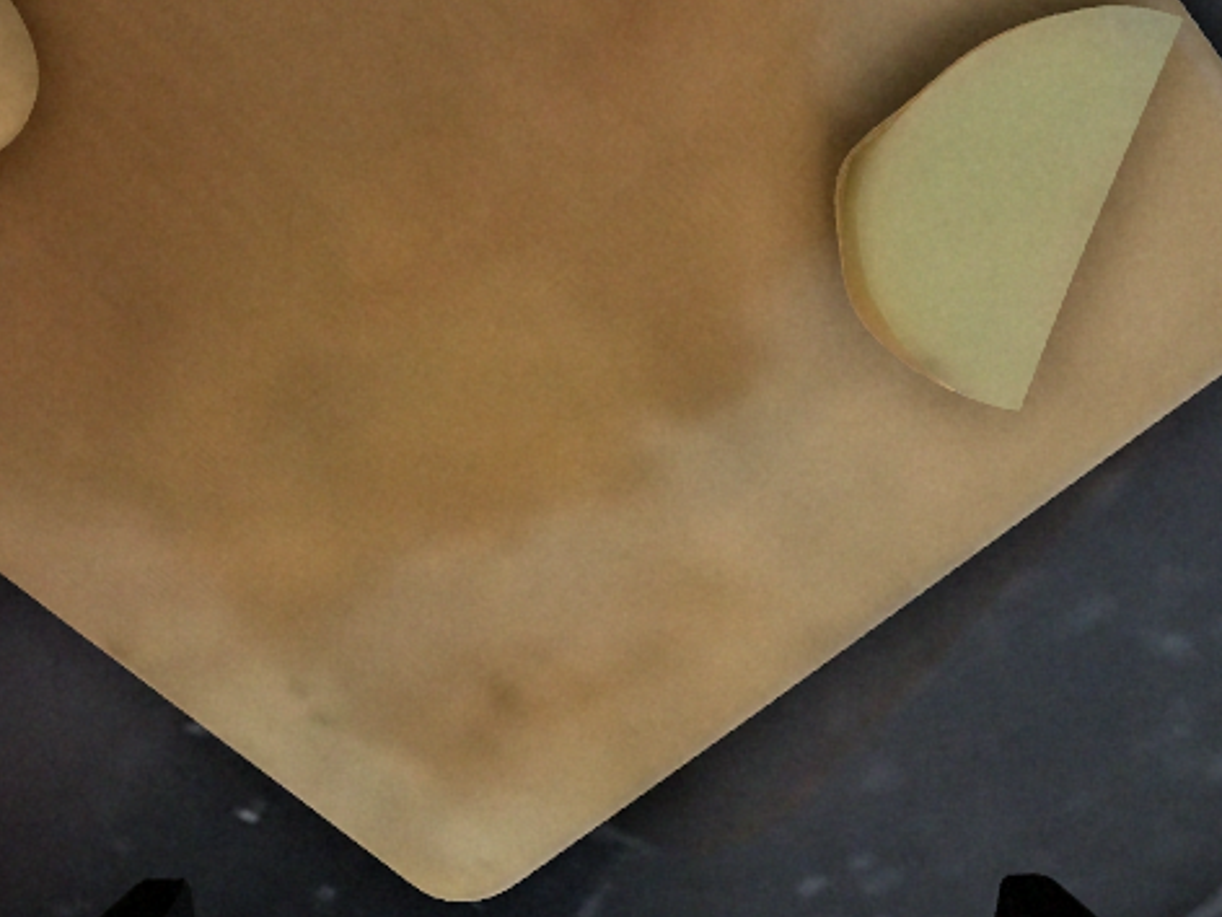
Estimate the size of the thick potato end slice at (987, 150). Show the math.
Actual size ≈ 4.2 cm
Edges: (900, 359), (1043, 18)
Size in pixels = √((1043 − 900)² + (359 − 18)²) = 370 px
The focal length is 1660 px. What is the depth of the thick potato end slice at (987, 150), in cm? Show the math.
Depth = focal length × actual size / size in pixels = 1660 × 4.2 / 370 = 18.8 cm
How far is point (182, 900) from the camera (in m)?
0.104
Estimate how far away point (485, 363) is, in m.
0.210
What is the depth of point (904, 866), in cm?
26.7
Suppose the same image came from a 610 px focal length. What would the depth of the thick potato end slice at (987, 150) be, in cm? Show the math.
Depth = focal length × actual size / size in pixels = 610 × 4.2 / 370 = 6.9 cm
